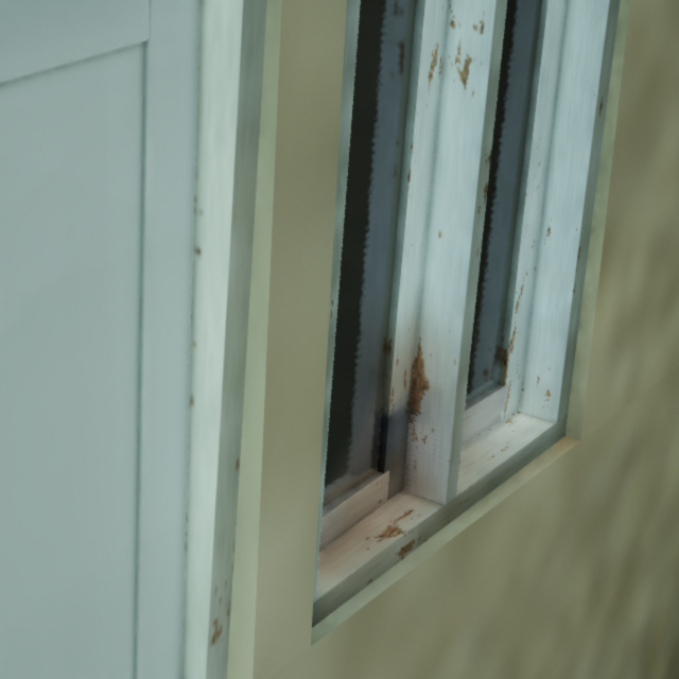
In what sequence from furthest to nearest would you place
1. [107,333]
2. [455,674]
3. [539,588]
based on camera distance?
[539,588], [455,674], [107,333]

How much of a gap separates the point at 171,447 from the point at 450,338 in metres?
0.742

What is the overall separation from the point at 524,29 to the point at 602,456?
97.2 cm

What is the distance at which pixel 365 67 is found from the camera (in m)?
3.049

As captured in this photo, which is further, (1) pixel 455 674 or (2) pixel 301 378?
(1) pixel 455 674

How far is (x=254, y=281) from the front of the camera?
276.1 cm

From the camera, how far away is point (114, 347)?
2.639 metres

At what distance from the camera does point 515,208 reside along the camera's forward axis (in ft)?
11.994

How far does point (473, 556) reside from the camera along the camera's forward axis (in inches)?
141.30

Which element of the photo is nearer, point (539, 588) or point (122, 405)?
point (122, 405)

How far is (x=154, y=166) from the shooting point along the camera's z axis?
102.33 inches

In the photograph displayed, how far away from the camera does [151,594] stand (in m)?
2.860

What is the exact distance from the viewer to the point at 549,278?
12.356 feet

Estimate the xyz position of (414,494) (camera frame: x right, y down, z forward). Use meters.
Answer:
(0.135, 0.280, 3.541)

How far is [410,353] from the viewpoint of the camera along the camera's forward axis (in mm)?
3423

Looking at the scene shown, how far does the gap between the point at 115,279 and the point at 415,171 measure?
80.1cm

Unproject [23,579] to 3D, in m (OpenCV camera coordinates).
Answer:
(-0.417, 0.317, 2.599)

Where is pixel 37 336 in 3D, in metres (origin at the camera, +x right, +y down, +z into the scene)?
(-0.382, -0.003, 2.493)

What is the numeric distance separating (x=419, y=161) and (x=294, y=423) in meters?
0.582

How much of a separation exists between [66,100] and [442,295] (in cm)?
110.1

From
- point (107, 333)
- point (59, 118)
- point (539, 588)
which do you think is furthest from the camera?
point (539, 588)

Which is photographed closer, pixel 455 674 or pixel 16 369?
pixel 16 369

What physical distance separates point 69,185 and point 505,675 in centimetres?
176.8
